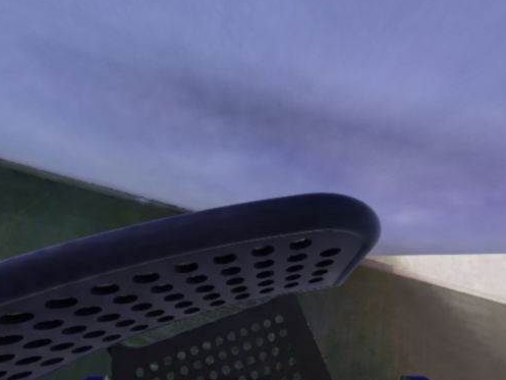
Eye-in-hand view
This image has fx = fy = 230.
is pixel (x=463, y=139) more right than the gripper fingers
=> Yes
Tell me whether the jaws would still fall short of pixel (x=463, y=139) once pushed 10 centimeters along their axis.
=> No
what's the forward distance to pixel (x=289, y=340) from the fingertips along the tool axis
Tell me briefly.
=> Close to 30.4 centimeters.
In a straight line, how far is pixel (x=70, y=7) from the fingertips? Tell me briefly.
=> 20.6 centimeters away.
